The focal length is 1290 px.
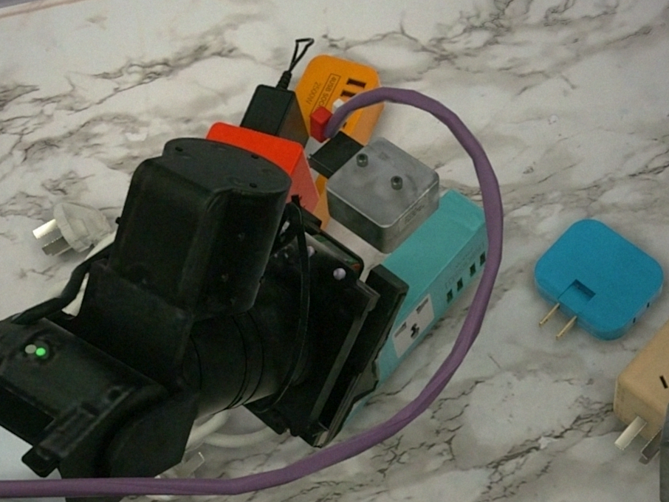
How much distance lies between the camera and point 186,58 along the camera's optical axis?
2.933 feet

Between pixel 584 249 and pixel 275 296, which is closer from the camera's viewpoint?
pixel 275 296

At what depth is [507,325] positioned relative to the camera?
76.5 centimetres

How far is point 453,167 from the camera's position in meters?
0.82

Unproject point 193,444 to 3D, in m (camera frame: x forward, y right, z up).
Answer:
(0.737, -0.081, -0.111)

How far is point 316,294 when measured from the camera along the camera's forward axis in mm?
629

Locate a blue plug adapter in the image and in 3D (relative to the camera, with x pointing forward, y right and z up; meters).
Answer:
[613, 260], at (0.756, 0.164, -0.005)

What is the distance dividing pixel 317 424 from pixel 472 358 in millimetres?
144

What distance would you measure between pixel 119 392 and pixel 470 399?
30.7cm

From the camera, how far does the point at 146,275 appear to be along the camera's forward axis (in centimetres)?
52.3

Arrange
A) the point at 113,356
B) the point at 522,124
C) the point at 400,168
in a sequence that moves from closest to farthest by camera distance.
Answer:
the point at 113,356, the point at 400,168, the point at 522,124

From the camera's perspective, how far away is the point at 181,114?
87.3 centimetres

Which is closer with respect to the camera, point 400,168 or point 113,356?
point 113,356

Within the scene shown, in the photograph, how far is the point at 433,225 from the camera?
745 mm

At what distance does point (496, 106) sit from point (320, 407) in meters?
0.28

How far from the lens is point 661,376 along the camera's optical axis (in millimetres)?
676

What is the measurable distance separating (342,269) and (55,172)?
1.051 feet

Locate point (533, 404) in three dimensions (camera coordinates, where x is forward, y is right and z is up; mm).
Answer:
(740, 115, -89)
